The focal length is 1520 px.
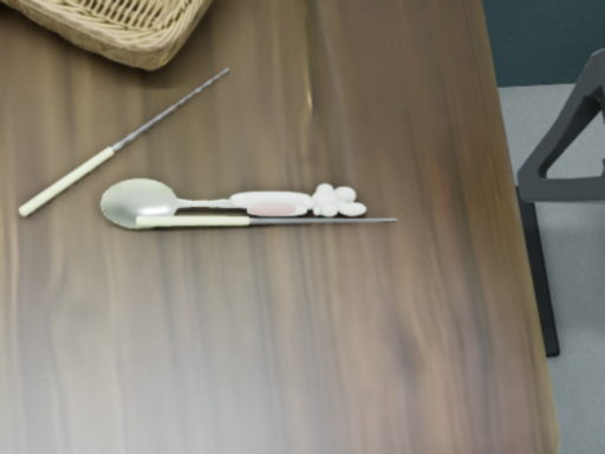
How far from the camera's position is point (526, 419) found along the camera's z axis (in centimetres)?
105.8

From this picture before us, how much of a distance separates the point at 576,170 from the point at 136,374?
832mm

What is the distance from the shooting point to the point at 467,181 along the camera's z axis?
1115 millimetres

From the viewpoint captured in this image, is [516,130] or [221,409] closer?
[221,409]

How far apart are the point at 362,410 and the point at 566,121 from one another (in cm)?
43.2

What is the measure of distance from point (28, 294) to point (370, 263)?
0.790 ft

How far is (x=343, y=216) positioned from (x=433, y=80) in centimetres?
13.1

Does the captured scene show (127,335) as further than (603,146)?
No

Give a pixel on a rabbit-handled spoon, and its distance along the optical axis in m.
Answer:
(118, 206), 1.069 m

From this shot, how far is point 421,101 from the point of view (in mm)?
1132

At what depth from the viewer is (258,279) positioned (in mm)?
1070

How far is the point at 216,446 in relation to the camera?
1027 millimetres

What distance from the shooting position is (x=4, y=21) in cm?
111.4

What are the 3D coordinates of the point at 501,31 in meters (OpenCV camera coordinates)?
(0.262, -0.258, 2.002)

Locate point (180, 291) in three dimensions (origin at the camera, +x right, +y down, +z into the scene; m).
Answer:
(-0.085, 0.045, 1.060)

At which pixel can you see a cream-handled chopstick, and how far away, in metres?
(170, 221), 1.066 metres

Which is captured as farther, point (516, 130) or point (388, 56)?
point (516, 130)

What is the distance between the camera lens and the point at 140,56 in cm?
108.3

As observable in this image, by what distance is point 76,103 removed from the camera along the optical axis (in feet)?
3.606
